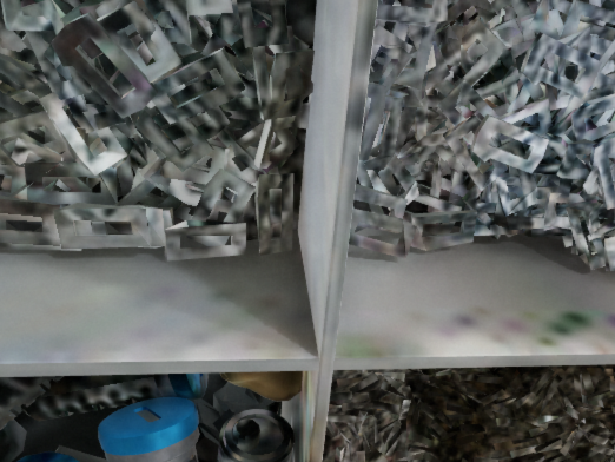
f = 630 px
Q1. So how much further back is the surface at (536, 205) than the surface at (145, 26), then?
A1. 22 millimetres

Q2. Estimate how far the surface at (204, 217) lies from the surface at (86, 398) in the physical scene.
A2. 42 millimetres

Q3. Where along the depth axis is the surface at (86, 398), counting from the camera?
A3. 113 millimetres

